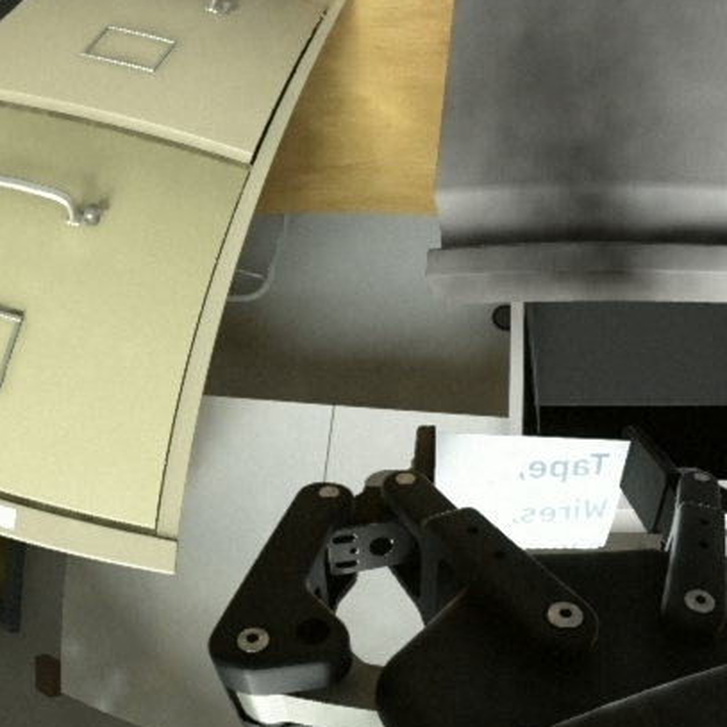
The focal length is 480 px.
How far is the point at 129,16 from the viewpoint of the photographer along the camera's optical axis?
0.38m

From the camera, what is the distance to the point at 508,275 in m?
0.14

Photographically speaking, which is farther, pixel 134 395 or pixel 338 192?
pixel 338 192

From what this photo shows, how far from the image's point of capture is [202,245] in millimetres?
353

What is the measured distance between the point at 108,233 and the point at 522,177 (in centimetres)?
30.9

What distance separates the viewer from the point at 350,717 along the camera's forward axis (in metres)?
0.06

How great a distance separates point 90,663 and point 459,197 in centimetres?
115.6

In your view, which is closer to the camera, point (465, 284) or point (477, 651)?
point (477, 651)

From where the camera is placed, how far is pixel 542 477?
150mm

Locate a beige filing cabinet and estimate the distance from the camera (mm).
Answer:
(6,295), 278 mm

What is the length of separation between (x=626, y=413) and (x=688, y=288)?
0.86 meters

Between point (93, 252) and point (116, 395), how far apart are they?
111mm

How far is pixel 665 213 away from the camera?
0.13m

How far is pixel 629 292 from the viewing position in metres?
0.13

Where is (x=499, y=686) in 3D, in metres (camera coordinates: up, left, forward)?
(-0.048, -0.019, 0.057)

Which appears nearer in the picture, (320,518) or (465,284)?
(320,518)

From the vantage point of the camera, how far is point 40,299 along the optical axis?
289 mm

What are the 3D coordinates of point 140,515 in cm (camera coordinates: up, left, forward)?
(-9.6, 14.9, 27.9)
